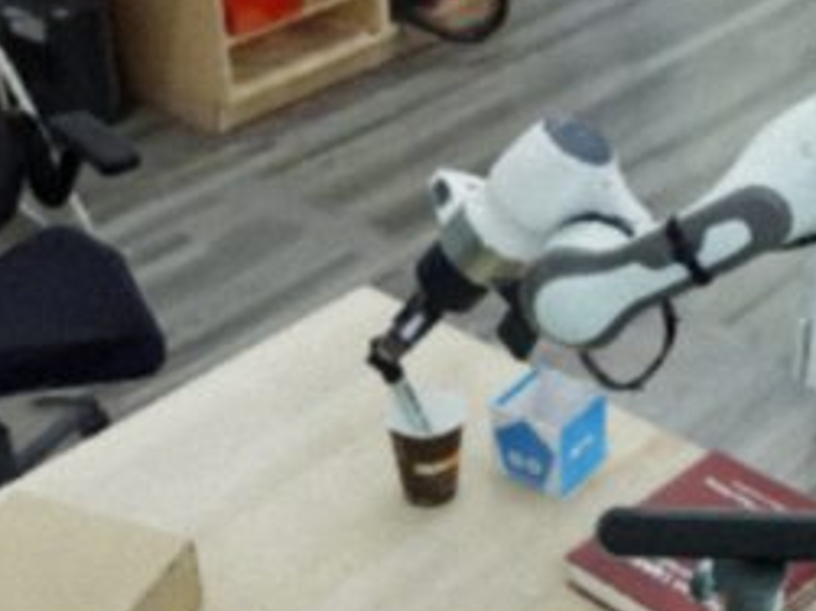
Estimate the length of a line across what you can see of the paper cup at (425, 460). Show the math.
Actual span ≈ 12.7 cm
Edges: (425, 387), (425, 506)
Span in pixels = 506 - 387 = 119 px
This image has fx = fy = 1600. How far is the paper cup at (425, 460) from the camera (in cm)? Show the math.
Distance from the camera = focal length × actual span / span in pixels = 1600 × 12.7 / 119 = 170.8 cm
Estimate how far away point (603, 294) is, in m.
1.404
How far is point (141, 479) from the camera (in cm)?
178.0
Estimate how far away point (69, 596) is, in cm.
149.7
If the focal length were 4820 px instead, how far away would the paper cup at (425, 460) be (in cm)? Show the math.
Distance from the camera = focal length × actual span / span in pixels = 4820 × 12.7 / 119 = 514.4 cm
